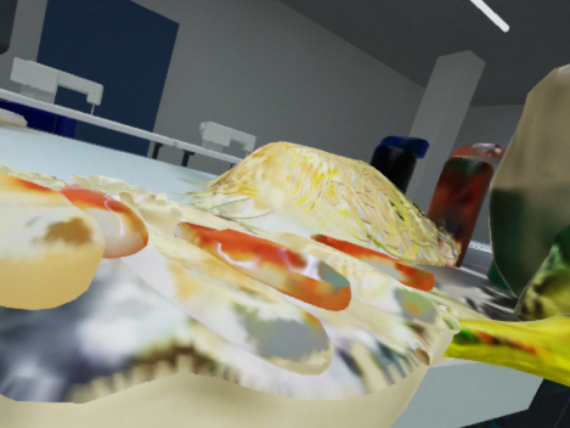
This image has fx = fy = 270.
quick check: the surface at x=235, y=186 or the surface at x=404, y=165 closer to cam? surface at x=235, y=186
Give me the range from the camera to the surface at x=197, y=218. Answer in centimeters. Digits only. 13.9
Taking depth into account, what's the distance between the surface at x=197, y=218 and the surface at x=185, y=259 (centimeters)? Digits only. 6.6
